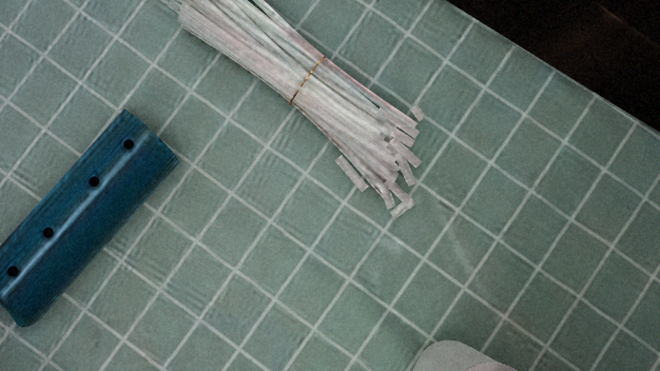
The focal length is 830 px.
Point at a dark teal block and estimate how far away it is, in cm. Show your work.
Pixel: (65, 230)
Opposite edges: (46, 193), (105, 246)
Apparent size = √((105 - 46)² + (246 - 193)²) = 79 px
True size ≈ 6.2 cm
Distance = focal length × true size / apparent size = 830 × 6.2 / 79 = 65.1 cm
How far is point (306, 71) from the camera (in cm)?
65.3
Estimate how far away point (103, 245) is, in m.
0.658
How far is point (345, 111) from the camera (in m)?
0.645
